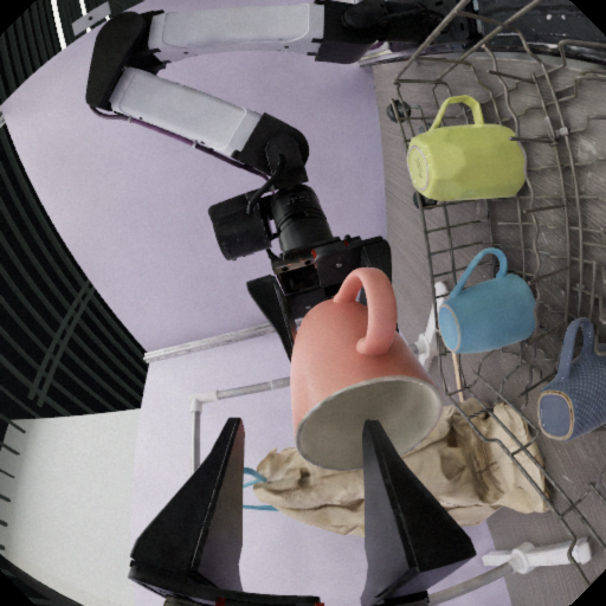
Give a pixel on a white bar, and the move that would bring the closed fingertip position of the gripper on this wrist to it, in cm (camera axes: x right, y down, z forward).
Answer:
[487,556], offset (39.2, 47.3, 19.1)

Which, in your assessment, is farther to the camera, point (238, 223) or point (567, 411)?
point (238, 223)

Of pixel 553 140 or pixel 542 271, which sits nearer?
pixel 553 140

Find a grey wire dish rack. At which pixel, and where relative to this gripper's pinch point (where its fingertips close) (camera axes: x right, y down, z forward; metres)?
(400, 115), offset (0.122, -0.304, 0.152)

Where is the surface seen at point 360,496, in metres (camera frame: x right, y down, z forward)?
(0.068, 0.229, 0.269)

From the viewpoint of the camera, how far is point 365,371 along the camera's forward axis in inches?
4.67

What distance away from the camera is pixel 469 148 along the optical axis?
190mm

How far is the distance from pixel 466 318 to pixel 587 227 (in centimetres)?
15.7

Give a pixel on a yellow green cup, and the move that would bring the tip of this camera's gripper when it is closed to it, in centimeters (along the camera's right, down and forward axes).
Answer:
[451,178], offset (13.1, -17.9, 7.9)

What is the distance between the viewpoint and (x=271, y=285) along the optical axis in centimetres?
21.5

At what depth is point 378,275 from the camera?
0.402 feet

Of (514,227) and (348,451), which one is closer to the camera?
(348,451)

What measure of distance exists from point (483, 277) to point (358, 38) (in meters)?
0.353

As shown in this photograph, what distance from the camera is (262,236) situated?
291 millimetres

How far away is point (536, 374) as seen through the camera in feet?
0.840

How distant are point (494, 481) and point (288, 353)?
35.4cm

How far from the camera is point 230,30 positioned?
19.0 centimetres

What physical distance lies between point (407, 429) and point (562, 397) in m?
0.125

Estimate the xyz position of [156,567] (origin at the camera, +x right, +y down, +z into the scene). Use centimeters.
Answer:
(-4.5, 8.1, 4.9)

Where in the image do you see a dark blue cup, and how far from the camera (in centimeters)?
[579,378], 12.9 centimeters

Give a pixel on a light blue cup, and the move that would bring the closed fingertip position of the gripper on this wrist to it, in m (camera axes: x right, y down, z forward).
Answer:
[501,321], offset (0.206, -0.049, 0.112)

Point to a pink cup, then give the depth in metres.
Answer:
[394,388], 0.183 metres

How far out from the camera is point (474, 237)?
0.342 m
